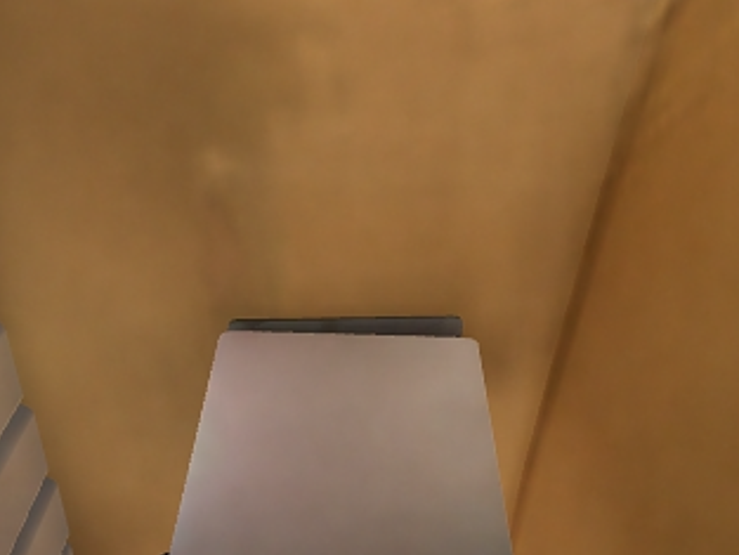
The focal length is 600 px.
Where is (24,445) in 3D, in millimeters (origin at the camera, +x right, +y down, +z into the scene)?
(-75, 36, 129)

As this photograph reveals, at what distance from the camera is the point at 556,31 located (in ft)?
0.335

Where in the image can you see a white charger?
(291, 482)

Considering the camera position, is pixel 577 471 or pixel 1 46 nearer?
pixel 1 46

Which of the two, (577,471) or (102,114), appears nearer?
(102,114)

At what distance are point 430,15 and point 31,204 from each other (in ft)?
0.259

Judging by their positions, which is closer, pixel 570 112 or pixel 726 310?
pixel 726 310

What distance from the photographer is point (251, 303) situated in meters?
0.124

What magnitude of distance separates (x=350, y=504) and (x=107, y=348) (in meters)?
0.065

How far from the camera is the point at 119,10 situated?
0.094 metres

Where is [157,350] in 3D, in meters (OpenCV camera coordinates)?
(-0.046, 0.016, 0.128)

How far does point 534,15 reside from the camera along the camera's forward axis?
10.0 cm

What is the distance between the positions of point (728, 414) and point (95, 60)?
111 millimetres

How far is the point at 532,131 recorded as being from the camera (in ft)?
0.363

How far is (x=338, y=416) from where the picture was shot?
107mm

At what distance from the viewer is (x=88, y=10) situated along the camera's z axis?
94mm

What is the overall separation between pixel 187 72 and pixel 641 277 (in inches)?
3.35

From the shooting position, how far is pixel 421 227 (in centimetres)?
11.9
